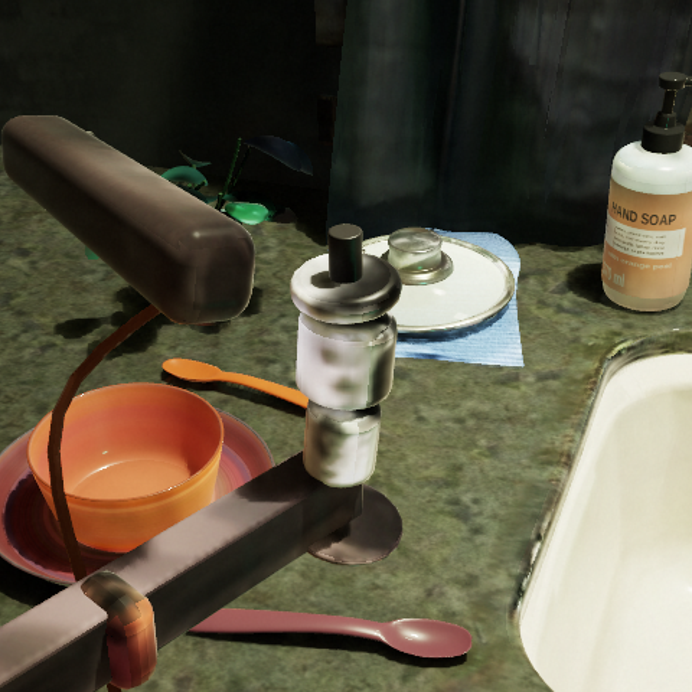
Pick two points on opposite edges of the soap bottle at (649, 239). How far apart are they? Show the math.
Real span ≈ 12.6 cm
Endpoints: (640, 311), (660, 154)
Span in the image = √((660 - 640)² + (311 - 154)²) = 158 px
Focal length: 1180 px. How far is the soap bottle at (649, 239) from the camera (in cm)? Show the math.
Distance = focal length · real span / span in the image = 1180 · 12.6 / 158 = 94.1 cm
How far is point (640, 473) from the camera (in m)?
0.924
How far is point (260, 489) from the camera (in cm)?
43.8
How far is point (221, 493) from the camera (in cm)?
75.2
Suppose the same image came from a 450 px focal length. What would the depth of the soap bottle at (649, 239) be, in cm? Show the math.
Distance = focal length · real span / span in the image = 450 · 12.6 / 158 = 35.9 cm
